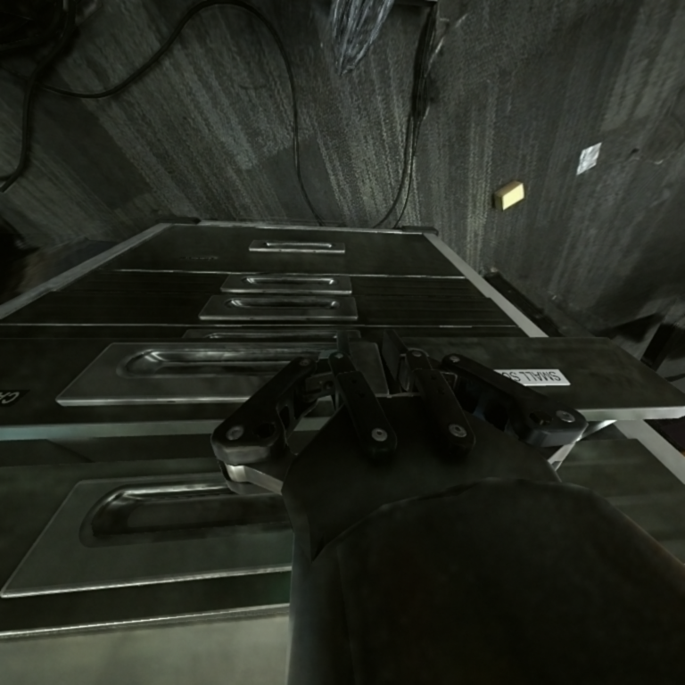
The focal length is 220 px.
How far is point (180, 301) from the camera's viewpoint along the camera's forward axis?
29.8cm

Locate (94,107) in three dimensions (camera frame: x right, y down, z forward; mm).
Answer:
(-602, -572, 528)

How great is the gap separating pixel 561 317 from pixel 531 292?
0.129 m

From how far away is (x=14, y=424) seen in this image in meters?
0.121

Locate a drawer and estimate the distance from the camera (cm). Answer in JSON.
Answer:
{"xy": [377, 259], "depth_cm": 45.1}

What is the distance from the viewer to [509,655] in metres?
0.021

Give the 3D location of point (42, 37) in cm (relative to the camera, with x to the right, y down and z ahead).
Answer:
(-62.7, -63.6, 45.3)

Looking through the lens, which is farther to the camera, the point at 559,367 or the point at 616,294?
the point at 616,294

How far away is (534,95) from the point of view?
1.819 feet

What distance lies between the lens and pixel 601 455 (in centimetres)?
17.1

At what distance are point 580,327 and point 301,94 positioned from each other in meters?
0.912

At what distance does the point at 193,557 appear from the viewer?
0.117 m

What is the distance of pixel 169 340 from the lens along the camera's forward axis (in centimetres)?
17.3

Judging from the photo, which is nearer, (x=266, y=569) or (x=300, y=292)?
(x=266, y=569)

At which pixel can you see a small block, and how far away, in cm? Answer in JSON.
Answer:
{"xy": [515, 191], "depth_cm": 65.9}

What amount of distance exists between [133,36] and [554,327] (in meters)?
1.201

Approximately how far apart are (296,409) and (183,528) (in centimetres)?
11.0

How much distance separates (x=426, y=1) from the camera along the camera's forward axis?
42.3cm

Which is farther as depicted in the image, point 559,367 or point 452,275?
point 452,275
